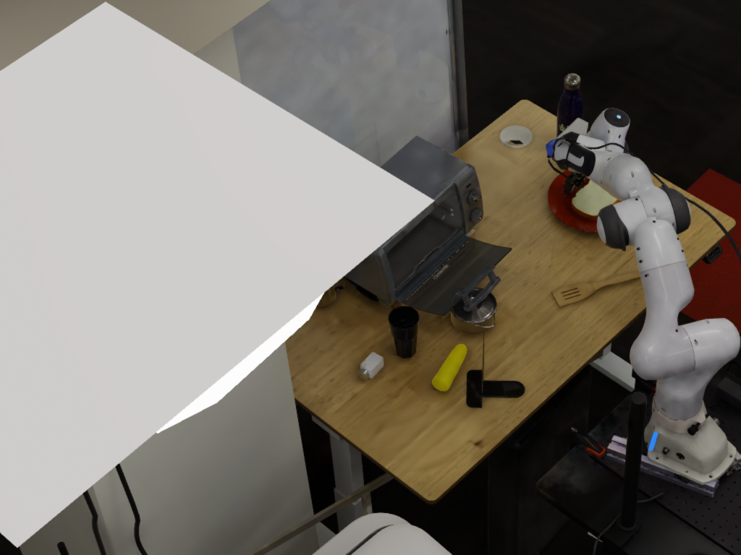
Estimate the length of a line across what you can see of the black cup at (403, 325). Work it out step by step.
Real span ≈ 14.1 cm
Edges: (403, 305), (403, 358)
Apparent span = 358 - 305 = 53 px
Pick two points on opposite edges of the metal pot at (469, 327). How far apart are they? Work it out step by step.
Real span ≈ 10.9 cm
Edges: (452, 322), (494, 323)
Apparent span = sqrt((494 - 452)^2 + (323 - 322)^2) = 42 px
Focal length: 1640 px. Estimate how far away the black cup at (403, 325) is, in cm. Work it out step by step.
Depth = focal length * real span / apparent span = 1640 * 14.1 / 53 = 436.3 cm
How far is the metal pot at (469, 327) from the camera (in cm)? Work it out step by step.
Depth = focal length * real span / apparent span = 1640 * 10.9 / 42 = 425.6 cm
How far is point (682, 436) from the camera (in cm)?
387.1
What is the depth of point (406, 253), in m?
4.297
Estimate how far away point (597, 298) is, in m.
4.253
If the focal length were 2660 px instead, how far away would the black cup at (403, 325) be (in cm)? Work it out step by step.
Depth = focal length * real span / apparent span = 2660 * 14.1 / 53 = 707.7 cm
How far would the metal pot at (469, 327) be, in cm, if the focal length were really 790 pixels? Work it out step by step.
Depth = focal length * real span / apparent span = 790 * 10.9 / 42 = 205.0 cm
